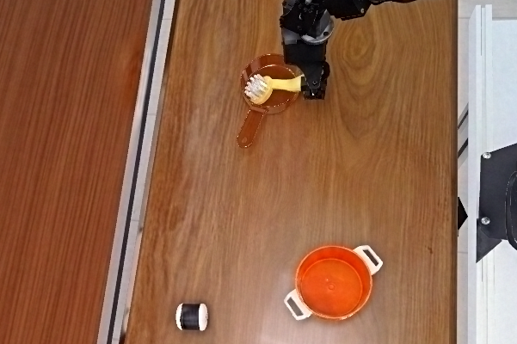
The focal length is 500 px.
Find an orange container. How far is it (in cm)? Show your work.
Position in the image: (336, 282)
Edge pixels: (333, 245), (333, 320)
Size in pixels = 320 - 245 = 75 px
Actual size: about 8.8 cm
Distance = focal length * actual size / size in pixels = 500 * 8.8 / 75 = 58.7 cm
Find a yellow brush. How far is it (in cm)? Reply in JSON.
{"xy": [262, 86], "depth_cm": 68.4}
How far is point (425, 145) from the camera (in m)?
0.64
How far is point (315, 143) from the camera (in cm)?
67.6
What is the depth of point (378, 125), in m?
0.66
